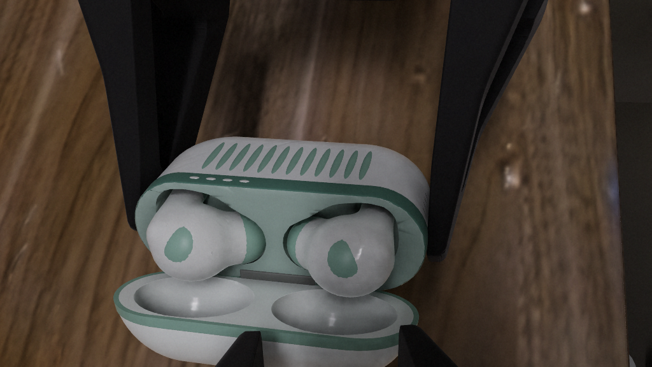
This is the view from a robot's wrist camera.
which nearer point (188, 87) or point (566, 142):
Point (188, 87).
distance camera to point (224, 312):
14.6 centimetres.
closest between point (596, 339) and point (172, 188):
Point (172, 188).
